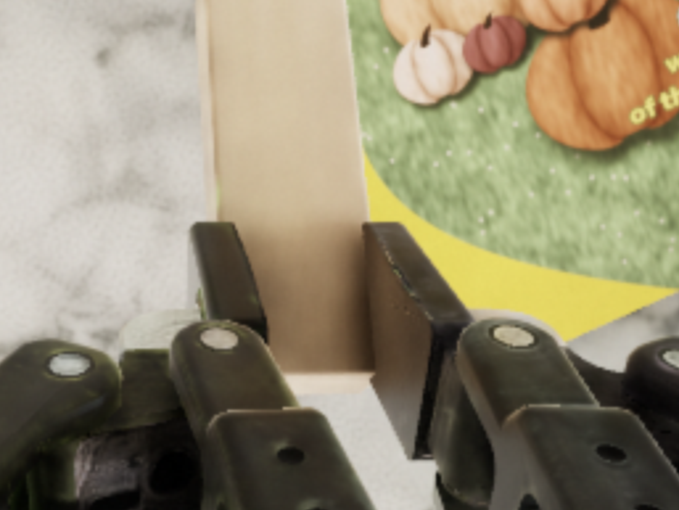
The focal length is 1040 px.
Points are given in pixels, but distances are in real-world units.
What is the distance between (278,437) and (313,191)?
7.8 cm

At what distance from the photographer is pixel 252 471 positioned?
0.308 feet

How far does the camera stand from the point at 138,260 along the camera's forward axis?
26.6cm

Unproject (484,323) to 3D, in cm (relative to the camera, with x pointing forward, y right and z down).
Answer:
(13.5, 1.7, 0.9)

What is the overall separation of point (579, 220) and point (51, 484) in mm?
198

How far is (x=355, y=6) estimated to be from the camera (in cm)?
26.1

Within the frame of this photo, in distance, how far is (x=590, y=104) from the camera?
0.281 m

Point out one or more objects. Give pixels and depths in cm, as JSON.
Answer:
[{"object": "wooden block", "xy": [252, 175], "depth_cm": 17.1}]

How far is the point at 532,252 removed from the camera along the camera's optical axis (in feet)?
0.938

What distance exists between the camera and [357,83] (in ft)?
0.869

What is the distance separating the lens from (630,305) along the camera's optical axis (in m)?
0.296

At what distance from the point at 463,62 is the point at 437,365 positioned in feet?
0.472

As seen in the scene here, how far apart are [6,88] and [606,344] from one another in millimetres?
174

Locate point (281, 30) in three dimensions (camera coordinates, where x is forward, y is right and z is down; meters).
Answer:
(0.181, -0.011, -0.039)

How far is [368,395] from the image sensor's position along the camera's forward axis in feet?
0.947
